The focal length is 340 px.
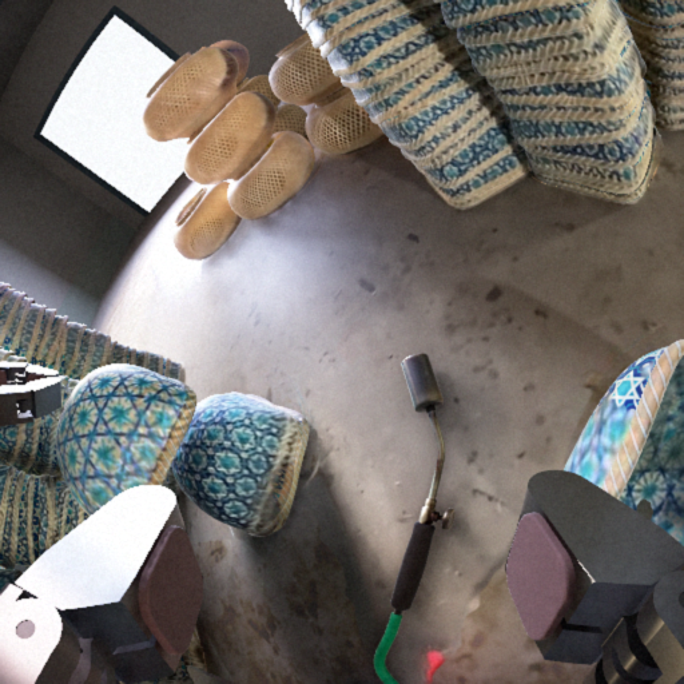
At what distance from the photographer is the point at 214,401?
0.50 meters

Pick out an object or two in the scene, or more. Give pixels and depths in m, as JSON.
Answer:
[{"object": "handheld gas torch", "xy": [405, 589], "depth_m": 0.312}, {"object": "round tan woven container", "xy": [237, 131], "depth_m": 0.768}, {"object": "blue patterned square basket", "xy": [131, 426], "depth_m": 0.296}]

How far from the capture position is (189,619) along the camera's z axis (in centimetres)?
6.0

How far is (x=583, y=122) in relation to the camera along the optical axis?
29.2 cm

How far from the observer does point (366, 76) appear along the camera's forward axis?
15.61 inches

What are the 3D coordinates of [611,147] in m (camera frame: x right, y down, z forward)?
(0.364, -0.263, 0.295)

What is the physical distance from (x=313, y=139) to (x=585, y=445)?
0.99 m

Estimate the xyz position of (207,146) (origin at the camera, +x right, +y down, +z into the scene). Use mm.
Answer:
(-376, -548, 777)

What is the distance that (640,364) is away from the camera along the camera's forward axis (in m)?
0.16

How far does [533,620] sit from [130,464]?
14.23 inches

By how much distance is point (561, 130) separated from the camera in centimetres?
33.2

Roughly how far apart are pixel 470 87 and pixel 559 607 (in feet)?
2.00

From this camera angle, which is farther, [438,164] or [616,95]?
[438,164]

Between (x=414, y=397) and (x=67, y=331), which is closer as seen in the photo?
(x=414, y=397)

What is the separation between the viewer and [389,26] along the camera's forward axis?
0.34m

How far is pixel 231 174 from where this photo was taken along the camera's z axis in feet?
2.96

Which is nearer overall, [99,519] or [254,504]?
[99,519]

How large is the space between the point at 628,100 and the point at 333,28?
0.42 meters
